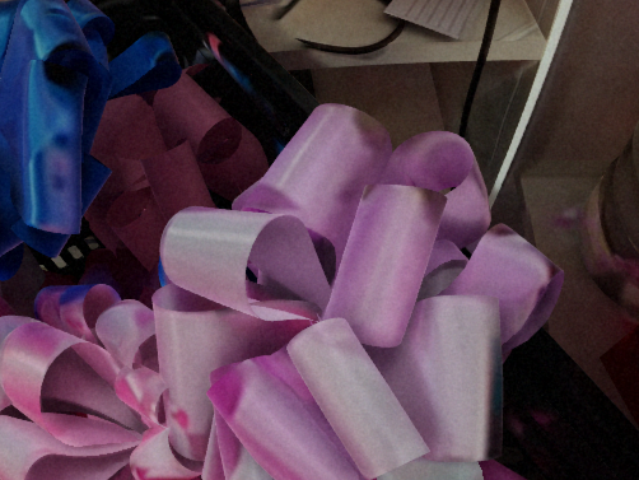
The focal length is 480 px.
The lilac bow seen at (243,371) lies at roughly 3.6 in from the camera.
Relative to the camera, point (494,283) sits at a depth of 4.3 in.
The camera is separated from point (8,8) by 5.2 in.
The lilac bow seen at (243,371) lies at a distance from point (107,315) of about 2.7 in.
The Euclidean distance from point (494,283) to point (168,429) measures 3.5 in.
